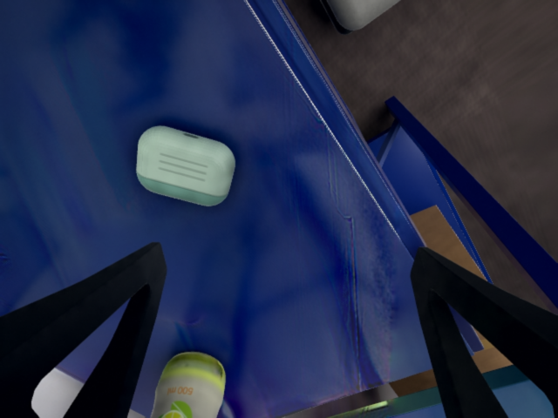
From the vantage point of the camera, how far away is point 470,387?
3.59 inches

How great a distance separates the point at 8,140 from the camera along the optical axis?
21.8cm

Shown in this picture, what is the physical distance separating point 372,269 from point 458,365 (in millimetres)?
180

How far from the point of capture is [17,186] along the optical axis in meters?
0.238

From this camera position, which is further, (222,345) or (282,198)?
(222,345)

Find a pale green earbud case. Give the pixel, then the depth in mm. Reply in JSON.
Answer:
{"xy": [174, 177], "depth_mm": 207}

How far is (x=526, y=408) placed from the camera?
394 millimetres

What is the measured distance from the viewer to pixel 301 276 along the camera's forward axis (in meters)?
0.279

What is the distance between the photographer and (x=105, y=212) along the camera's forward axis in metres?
0.248

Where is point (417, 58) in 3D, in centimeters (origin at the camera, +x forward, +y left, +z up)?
(87.6, -36.7, 40.0)

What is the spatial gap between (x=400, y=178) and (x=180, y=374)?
2.710 feet

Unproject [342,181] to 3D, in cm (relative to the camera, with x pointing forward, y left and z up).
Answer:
(22.7, -4.4, 1.9)

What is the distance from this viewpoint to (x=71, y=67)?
191mm

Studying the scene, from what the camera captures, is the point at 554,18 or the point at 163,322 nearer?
the point at 163,322

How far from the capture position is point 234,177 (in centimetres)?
22.8

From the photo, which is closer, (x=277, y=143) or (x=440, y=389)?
(x=440, y=389)

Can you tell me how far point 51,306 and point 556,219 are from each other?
4.845ft

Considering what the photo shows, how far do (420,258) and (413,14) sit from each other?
915 millimetres
